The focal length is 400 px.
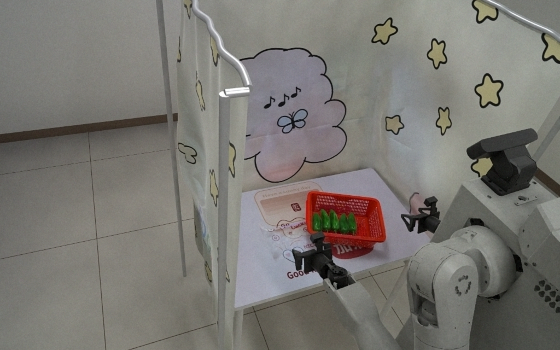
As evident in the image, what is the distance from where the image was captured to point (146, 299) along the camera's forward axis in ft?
7.56

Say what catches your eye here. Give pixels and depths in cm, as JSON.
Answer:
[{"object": "red plastic basket", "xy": [370, 244], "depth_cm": 176.5}]

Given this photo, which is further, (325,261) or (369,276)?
(369,276)

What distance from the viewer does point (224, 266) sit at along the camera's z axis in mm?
1102

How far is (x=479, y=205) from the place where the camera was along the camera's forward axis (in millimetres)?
886

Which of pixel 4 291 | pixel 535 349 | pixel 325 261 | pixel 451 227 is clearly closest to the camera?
pixel 535 349

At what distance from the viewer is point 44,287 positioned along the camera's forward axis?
229.4cm

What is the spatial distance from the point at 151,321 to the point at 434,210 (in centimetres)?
162.0

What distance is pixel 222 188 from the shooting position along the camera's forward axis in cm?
90.1

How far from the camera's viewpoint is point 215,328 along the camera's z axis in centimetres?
221.6

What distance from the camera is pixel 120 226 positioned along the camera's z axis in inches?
105.25

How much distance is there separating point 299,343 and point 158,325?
77.8cm

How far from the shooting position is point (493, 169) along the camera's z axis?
907 millimetres

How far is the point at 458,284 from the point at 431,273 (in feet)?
0.18

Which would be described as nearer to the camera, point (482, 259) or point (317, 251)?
point (482, 259)

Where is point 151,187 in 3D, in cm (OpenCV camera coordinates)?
(-95.6, 9.1, 297.4)

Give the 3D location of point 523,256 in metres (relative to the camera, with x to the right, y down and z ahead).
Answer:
(0.492, 0.166, 0.812)

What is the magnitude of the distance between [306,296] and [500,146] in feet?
5.83
